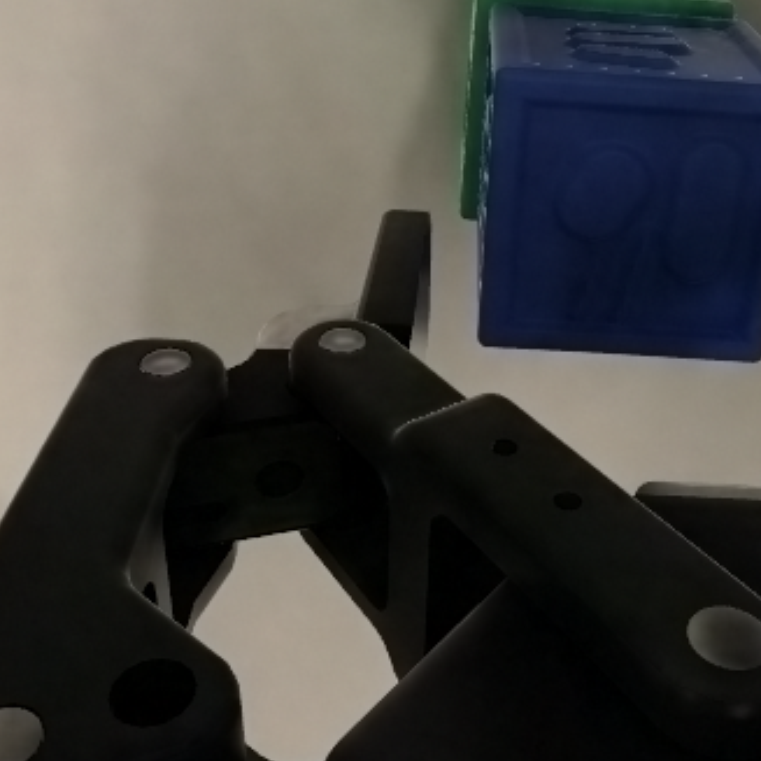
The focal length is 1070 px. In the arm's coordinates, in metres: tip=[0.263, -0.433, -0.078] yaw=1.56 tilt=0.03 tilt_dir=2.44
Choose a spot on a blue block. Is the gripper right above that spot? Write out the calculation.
Blue block: at (673, 117)
Where the gripper would land: (658, 211)
Offset right in the picture ≈ 0.001 m
Offset up in the picture ≈ 0.017 m
Picture right, in the arm's axes = (cos(yaw), sin(yaw)) = (cos(1.56), sin(1.56)) = (0.011, 1.000)
Picture up, in the arm's axes = (-sin(yaw), cos(yaw)) = (-1.000, 0.011)
Move = offset right * picture right + offset up * picture up = 0.001 * (0.011, 1.000) + 0.017 * (-1.000, 0.011) = (-0.017, 0.001) m
Goal = tip + move = (0.263, -0.433) + (-0.017, 0.001) = (0.246, -0.432) m
Length of the move = sqrt((-0.017)^2 + 0.001^2) = 0.017 m
Lined up (within 0.02 m)? 0.017 < 0.02, so yes
